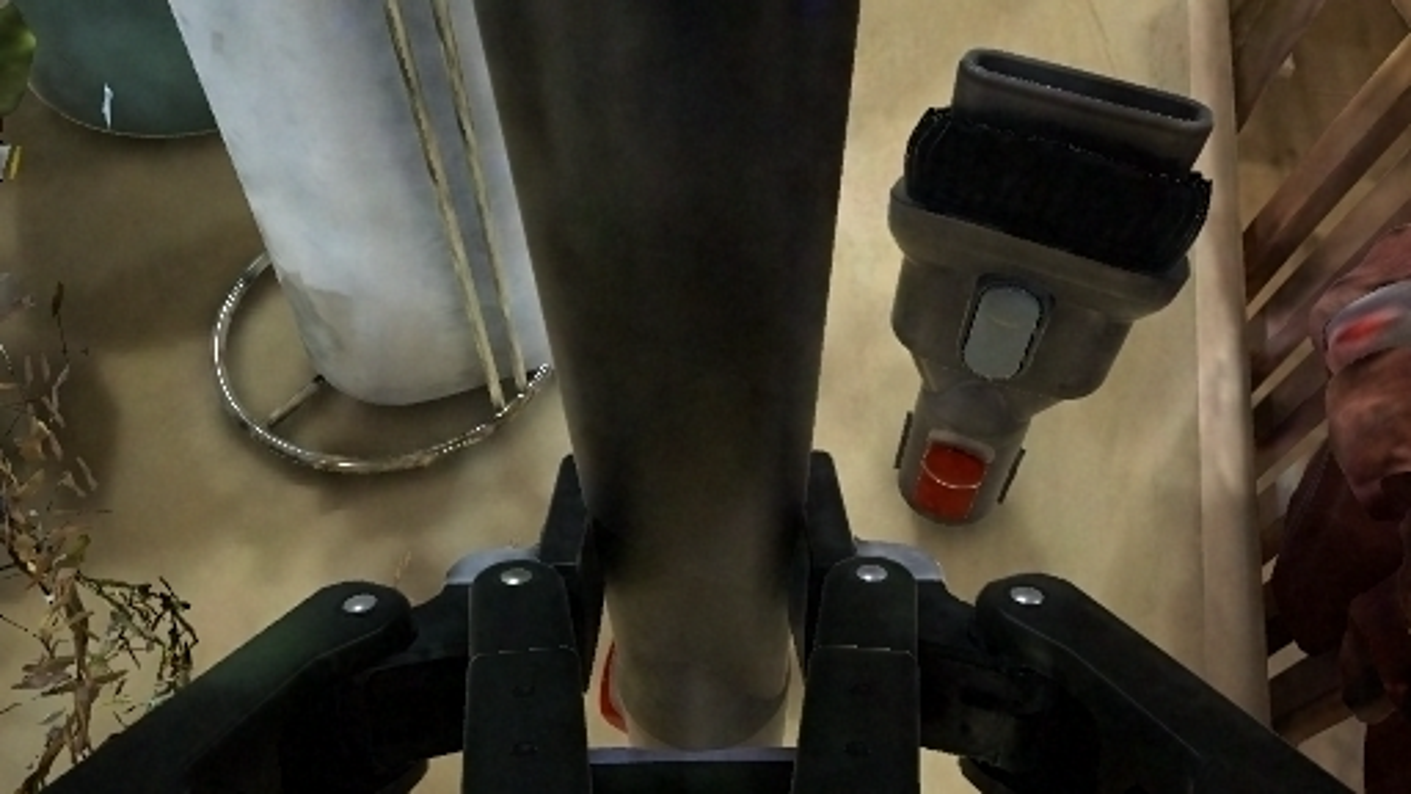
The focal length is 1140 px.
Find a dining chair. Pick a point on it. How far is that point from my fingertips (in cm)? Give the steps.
Where the fingertips would meet: pixel (696, 509), depth ≈ 19.3 cm
Dining chair: pixel (1263, 260), depth ≈ 54.0 cm
Forward = object depth − fingertip depth = 54.0 − 19.3 = 34.7 cm
Right of the fingertips ≈ 26.4 cm
Down from the fingertips ≈ -8.3 cm
Straight-line distance = √(forward² + right² + down²) = √(34.7² + 26.4² + (-8.3)²) = 44.4 cm
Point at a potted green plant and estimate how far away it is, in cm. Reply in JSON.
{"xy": [86, 693], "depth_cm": 23.4}
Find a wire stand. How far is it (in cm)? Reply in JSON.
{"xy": [527, 395], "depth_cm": 39.3}
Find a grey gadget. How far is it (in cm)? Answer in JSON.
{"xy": [1051, 290], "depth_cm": 27.7}
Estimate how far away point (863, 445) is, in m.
0.39
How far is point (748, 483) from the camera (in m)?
0.15
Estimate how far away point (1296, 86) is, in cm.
163.6
